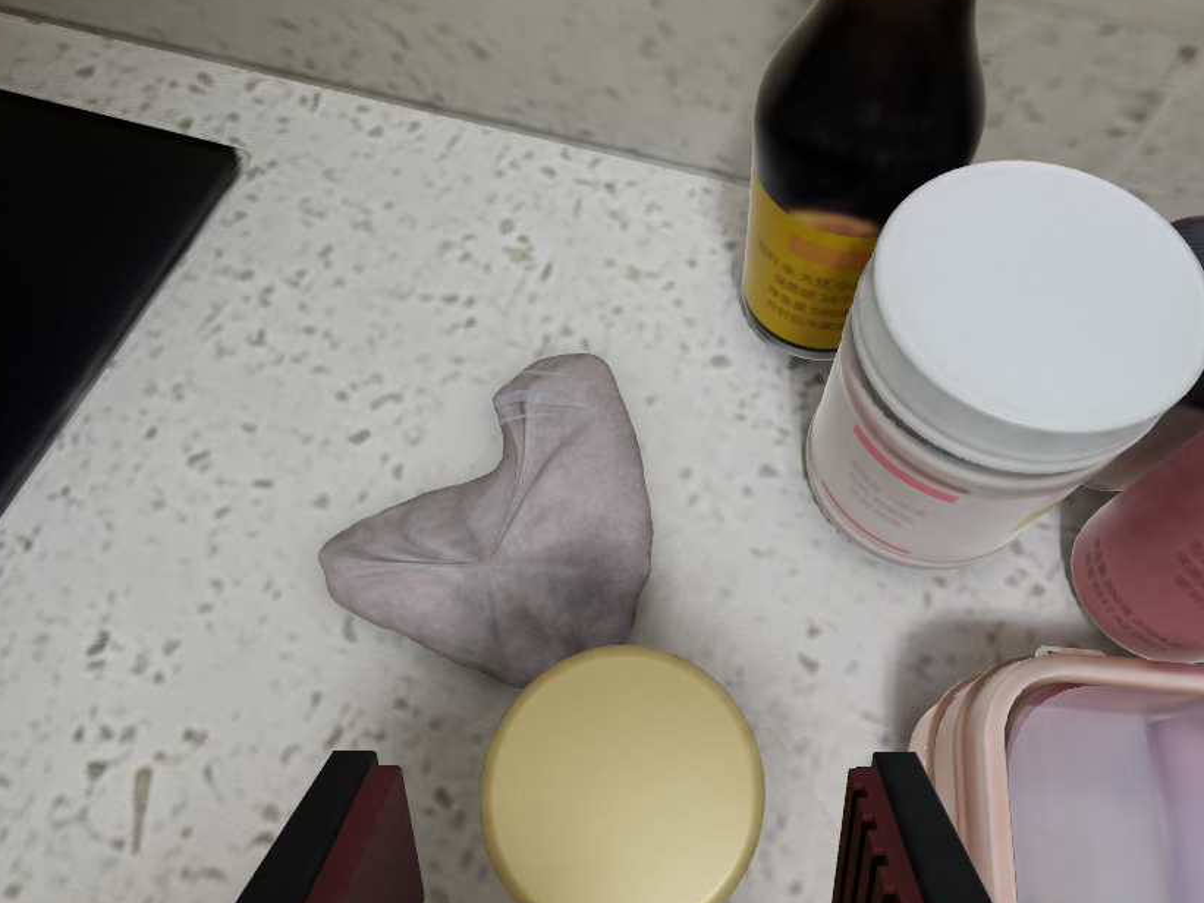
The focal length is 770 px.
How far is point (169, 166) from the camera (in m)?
0.37
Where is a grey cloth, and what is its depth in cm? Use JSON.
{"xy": [547, 592], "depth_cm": 27.0}
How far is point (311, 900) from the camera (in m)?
0.07
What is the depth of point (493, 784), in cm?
8.8
